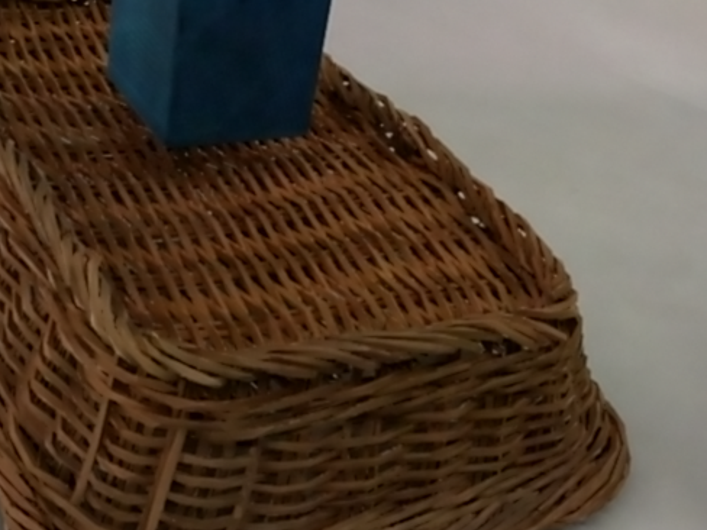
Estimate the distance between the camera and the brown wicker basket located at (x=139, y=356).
11.2 inches
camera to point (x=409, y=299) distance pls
13.5 inches
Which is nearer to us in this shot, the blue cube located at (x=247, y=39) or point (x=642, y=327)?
the blue cube located at (x=247, y=39)
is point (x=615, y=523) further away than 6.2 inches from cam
yes
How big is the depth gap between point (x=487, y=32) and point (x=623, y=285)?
7.5 inches
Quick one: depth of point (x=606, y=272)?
19.0 inches
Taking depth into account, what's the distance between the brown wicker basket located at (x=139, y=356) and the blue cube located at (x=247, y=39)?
4.5 inches
